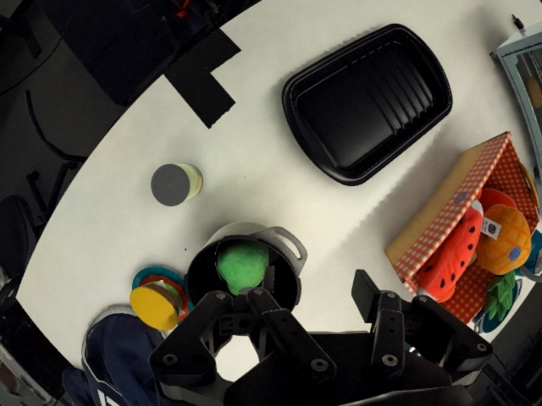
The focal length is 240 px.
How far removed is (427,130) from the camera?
0.884 ft

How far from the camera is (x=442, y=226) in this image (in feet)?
0.758

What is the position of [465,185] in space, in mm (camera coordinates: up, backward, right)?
(22, -240, 247)

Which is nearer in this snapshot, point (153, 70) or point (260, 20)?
point (260, 20)

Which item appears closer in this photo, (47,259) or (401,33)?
(401,33)

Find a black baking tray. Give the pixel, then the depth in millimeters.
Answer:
(348,128), 291 millimeters

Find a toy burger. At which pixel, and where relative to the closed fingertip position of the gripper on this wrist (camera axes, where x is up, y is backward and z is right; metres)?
(157, 308), offset (-0.082, -0.103, -0.176)

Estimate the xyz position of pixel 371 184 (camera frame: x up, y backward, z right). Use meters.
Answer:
(0.024, -0.306, 0.134)

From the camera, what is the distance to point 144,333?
29.9 centimetres

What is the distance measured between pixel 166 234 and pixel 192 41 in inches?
12.03

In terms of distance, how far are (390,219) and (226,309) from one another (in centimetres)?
28.5

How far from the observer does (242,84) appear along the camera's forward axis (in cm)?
27.9

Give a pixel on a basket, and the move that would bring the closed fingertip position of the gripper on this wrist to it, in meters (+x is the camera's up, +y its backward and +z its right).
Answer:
[484,171], offset (0.092, -0.049, 0.232)

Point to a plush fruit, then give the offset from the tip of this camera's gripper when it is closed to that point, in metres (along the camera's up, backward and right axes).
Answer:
(511, 238), offset (0.011, -0.019, 0.256)

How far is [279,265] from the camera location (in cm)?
31.0

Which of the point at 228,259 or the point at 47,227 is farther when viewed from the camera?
the point at 47,227

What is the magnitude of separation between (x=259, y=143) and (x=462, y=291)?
384 millimetres

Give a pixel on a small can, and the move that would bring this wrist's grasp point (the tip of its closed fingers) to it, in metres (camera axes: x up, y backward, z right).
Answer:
(173, 193), offset (0.063, -0.069, -0.131)

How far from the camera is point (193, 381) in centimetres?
6.3

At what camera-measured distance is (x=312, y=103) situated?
284mm

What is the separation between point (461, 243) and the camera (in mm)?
212

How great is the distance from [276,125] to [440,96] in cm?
25.3
